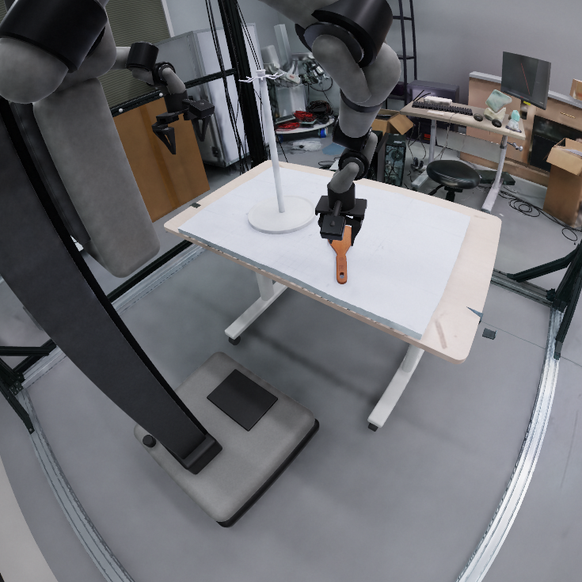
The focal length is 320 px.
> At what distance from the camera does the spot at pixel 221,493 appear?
Approx. 78.9 cm.
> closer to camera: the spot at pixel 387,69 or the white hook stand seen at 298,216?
The spot at pixel 387,69.
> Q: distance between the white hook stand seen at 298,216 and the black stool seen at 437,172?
Approx. 103.7 cm.
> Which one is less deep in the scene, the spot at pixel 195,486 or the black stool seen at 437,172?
The spot at pixel 195,486.
